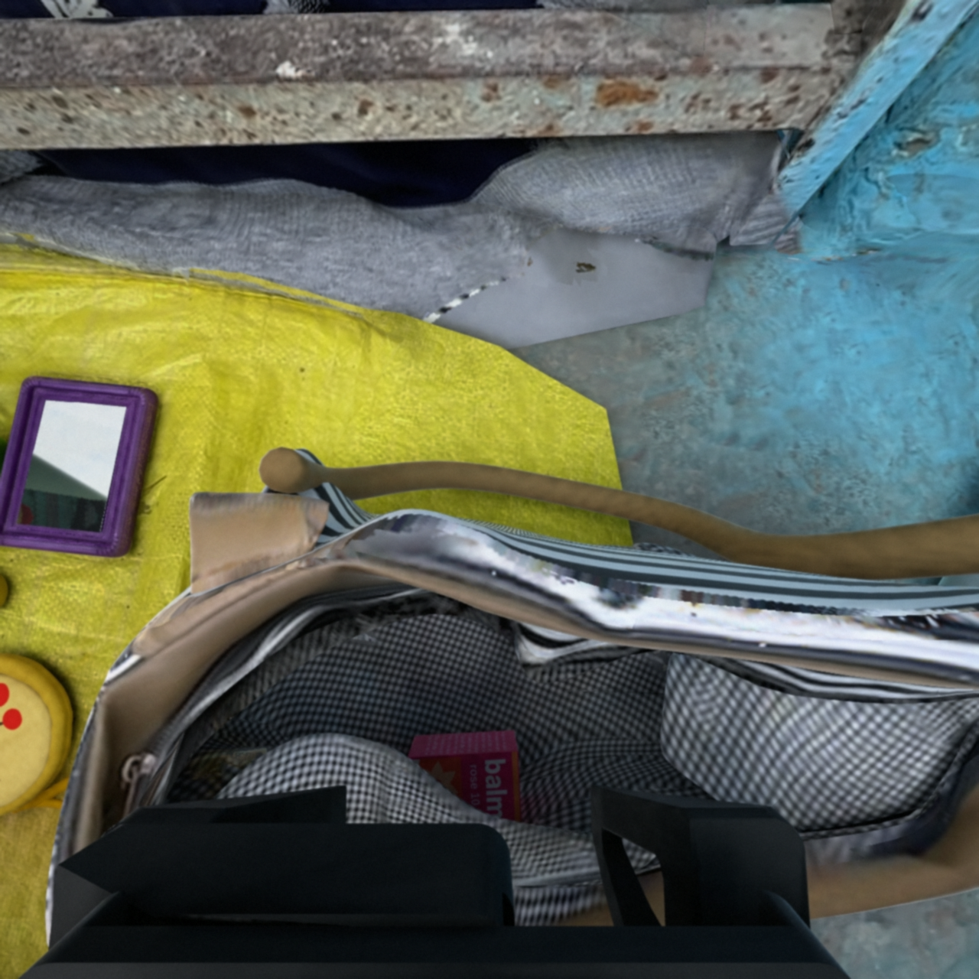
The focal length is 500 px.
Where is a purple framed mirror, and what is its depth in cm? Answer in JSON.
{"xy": [80, 498], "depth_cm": 33.7}
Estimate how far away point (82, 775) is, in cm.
13.3
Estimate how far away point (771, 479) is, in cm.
35.8
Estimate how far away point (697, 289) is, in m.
0.37
